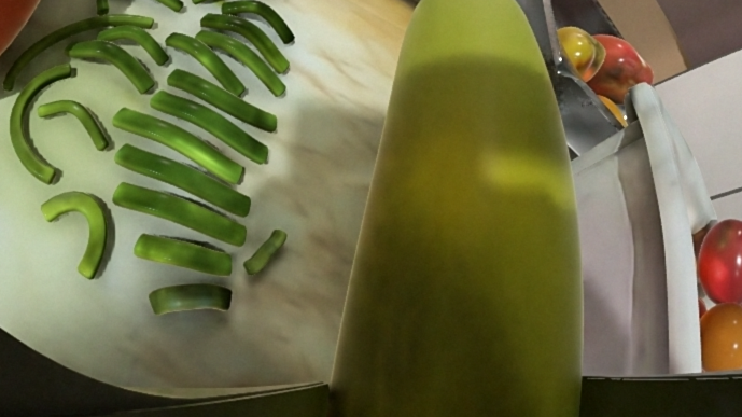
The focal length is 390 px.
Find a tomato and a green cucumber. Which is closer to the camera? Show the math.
Tomato: pixel (732, 266), depth ≈ 24.9 cm
Green cucumber: pixel (481, 255), depth ≈ 7.8 cm
Depths: 7.8 < 24.9
Closer: green cucumber
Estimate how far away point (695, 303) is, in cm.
13.6
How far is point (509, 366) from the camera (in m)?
0.071
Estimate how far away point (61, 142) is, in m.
0.083
